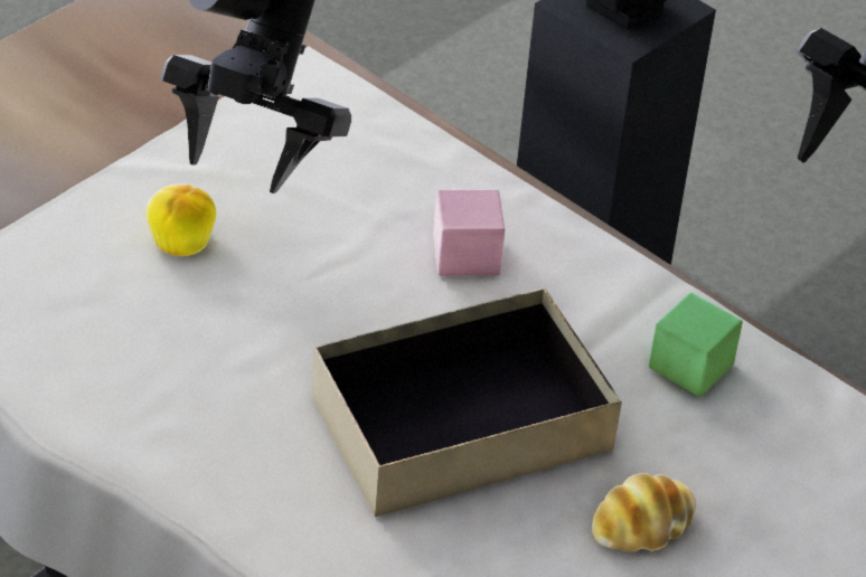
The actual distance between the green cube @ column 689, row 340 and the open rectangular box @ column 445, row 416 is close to 0.8 feet.
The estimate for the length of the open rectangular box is 0.8 feet.
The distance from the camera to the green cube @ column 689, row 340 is 7.0 feet.
